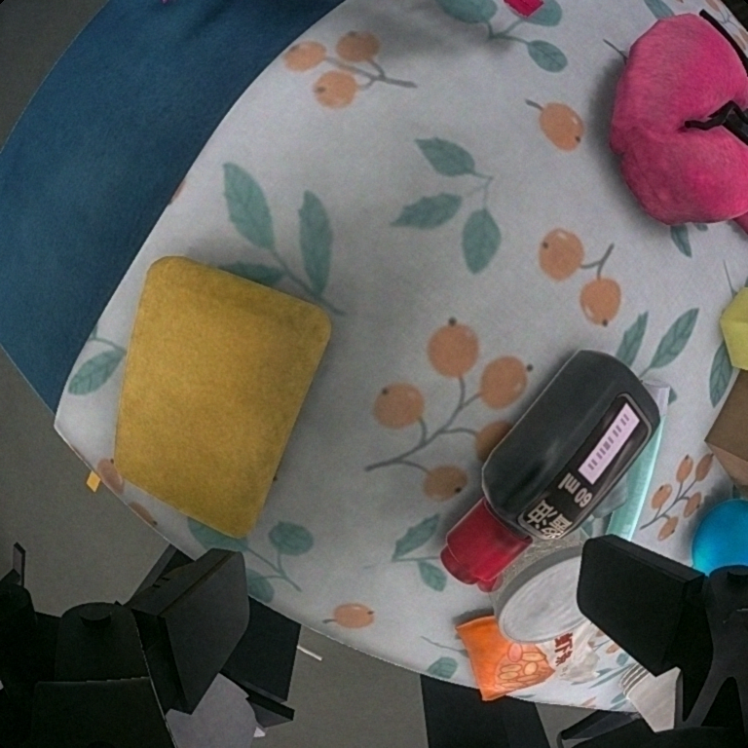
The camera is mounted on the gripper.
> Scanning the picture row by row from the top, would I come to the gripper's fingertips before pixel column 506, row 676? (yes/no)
Yes.
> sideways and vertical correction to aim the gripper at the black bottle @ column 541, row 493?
Move 2 inches right and 1 inch up.
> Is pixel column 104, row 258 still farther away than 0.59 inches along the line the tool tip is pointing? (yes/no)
yes
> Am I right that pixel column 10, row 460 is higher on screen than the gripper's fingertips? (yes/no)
Yes.
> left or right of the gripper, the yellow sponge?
Pretty sure it's left.
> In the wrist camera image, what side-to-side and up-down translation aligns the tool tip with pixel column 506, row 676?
I'd say 3 inches right and 5 inches down.
